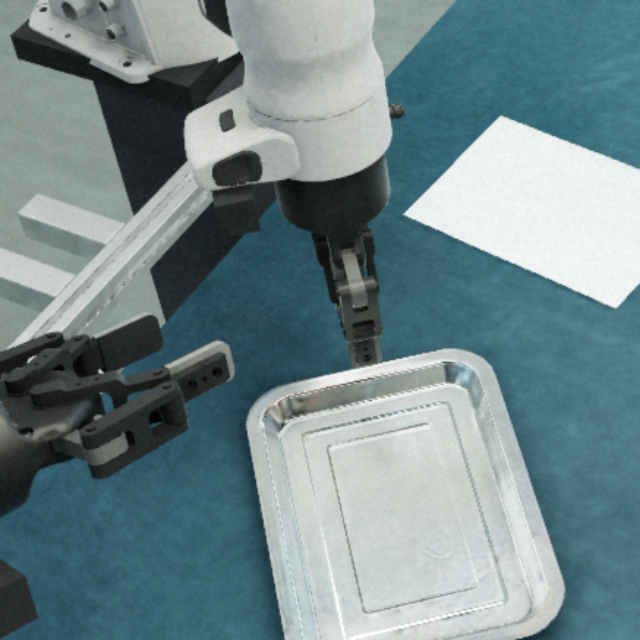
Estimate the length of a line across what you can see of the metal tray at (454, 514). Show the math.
True size ≈ 18.4 cm
Edge pixels: (268, 543), (530, 480)
Size in the image = √((530 - 268)² + (543 - 480)²) = 269 px
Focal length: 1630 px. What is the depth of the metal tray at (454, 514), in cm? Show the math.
Depth = focal length × true size / size in the image = 1630 × 18.4 / 269 = 111.5 cm
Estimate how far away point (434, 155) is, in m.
1.397
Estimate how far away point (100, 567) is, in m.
1.126
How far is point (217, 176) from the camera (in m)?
1.016
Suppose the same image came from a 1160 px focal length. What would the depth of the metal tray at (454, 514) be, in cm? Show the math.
Depth = focal length × true size / size in the image = 1160 × 18.4 / 269 = 79.3 cm
